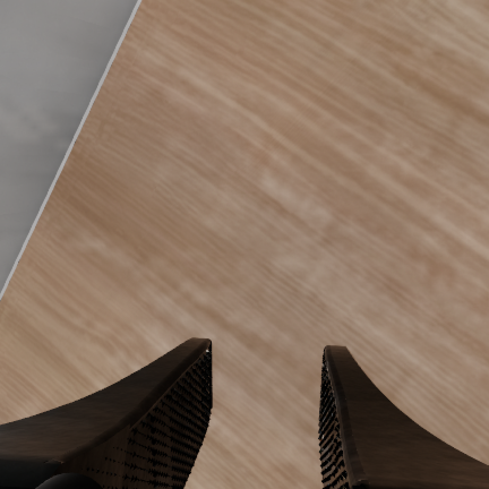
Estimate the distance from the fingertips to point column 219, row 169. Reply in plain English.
Distance from the claw tips to point column 219, row 169 is estimated at 0.152 metres.
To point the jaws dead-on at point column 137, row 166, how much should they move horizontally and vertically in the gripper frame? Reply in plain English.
Depth aside, aligning with point column 137, row 166 needs a move of 0.092 metres to the left and 0.039 metres up.
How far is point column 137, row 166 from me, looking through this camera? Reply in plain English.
The depth of point column 137, row 166 is 0.265 metres.
